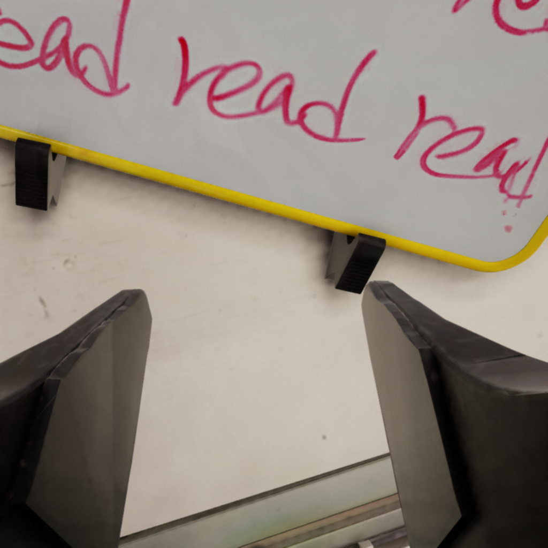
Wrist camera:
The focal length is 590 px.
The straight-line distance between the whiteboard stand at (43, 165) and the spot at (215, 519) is 195 millimetres.
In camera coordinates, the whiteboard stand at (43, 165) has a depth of 240 millimetres.
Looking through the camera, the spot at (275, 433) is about 294 millimetres away.
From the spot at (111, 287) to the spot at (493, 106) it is 184 millimetres.
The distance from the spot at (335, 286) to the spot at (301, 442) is 83 millimetres.
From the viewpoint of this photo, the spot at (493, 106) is 234 millimetres away.
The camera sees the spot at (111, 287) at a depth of 280 millimetres.
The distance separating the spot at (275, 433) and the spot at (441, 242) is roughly 123 millimetres.
